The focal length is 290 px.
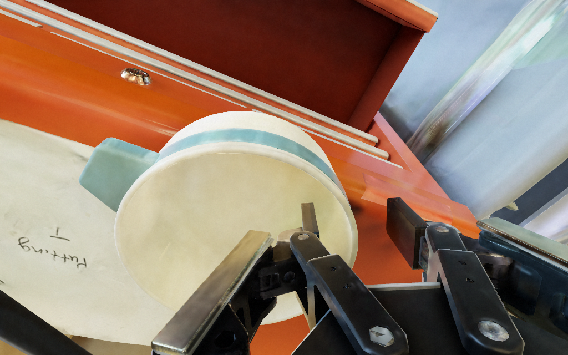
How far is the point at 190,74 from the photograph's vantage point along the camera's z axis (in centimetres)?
30.6

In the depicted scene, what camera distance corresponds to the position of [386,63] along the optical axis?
0.439 metres

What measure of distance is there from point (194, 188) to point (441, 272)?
0.500 feet

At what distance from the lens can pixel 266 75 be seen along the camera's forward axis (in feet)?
1.524

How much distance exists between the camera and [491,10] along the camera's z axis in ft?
1.822

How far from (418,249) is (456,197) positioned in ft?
1.149

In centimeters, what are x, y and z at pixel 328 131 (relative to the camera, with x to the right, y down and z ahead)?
(5.1, -5.3, 33.9)

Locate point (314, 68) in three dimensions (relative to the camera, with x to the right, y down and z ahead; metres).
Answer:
(0.047, -0.170, 0.460)

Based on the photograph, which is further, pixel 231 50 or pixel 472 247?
pixel 231 50

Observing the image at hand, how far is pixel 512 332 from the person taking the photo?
6.7 cm

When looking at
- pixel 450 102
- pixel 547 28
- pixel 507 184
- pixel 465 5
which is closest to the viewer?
pixel 507 184

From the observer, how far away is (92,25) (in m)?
0.315

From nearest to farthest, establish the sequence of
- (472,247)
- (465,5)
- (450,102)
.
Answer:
(472,247) → (450,102) → (465,5)

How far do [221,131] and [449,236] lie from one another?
10.6cm

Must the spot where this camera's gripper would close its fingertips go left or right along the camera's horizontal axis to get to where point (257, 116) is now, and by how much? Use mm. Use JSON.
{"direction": "left", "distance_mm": 52}

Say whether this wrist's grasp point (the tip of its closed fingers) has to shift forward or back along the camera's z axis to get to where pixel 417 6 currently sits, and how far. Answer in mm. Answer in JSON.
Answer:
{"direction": "forward", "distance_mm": 180}

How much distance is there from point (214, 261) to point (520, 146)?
1.305 ft

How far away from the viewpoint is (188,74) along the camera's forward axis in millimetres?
305

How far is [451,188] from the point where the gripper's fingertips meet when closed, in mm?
343

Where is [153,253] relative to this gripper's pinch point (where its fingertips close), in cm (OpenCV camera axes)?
(-11.7, 2.4, 0.9)

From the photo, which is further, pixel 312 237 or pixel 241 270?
pixel 312 237

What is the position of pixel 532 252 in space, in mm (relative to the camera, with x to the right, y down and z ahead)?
(84, 25, 100)

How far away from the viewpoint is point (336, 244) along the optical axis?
179 millimetres

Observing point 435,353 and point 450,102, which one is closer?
point 435,353

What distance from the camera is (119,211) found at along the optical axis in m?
0.135

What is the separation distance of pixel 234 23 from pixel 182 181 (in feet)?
1.059

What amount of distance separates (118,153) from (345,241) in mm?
121
